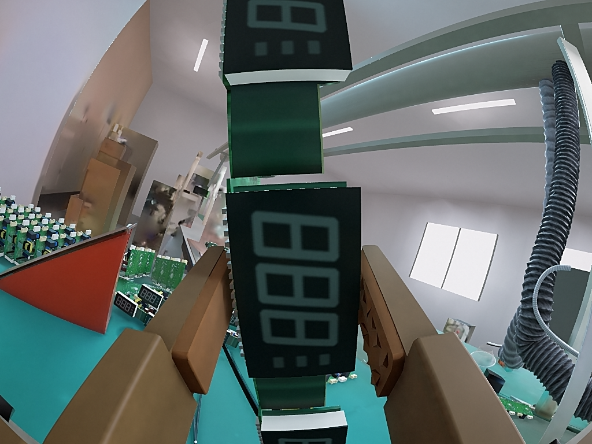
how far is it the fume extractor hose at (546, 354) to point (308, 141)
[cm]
Best guess: 59 cm.
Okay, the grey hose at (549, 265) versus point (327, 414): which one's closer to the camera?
Point (327, 414) is closer to the camera.
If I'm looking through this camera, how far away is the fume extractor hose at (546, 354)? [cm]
Somewhere near 27 cm.
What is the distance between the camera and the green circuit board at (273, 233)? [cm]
It's roughly 5 cm from the lens.
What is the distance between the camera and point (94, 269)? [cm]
Close to 28 cm.
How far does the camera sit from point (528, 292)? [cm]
35 cm or so.
